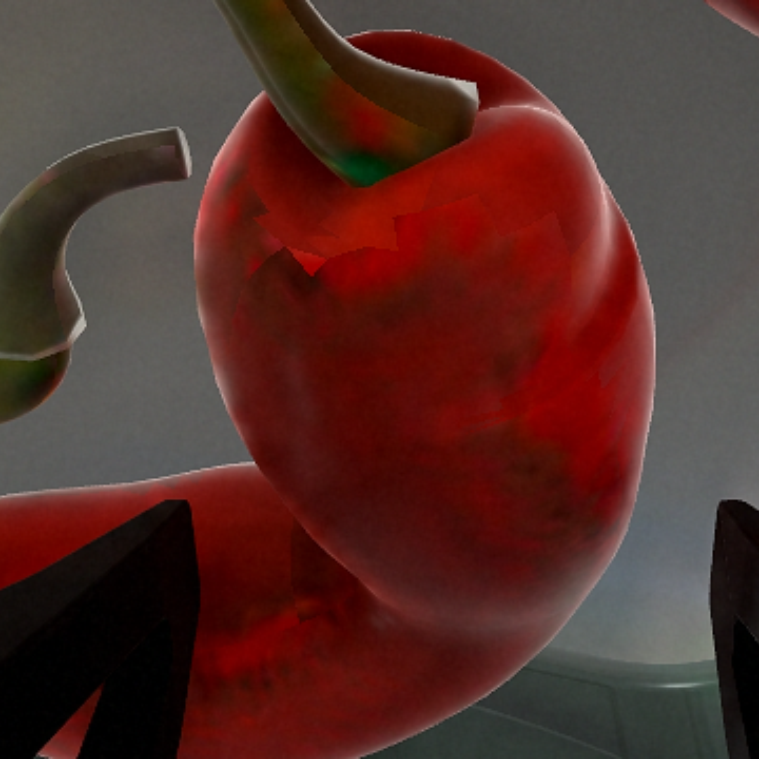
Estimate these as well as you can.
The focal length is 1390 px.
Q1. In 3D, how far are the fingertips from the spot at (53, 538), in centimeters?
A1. 5.2 cm

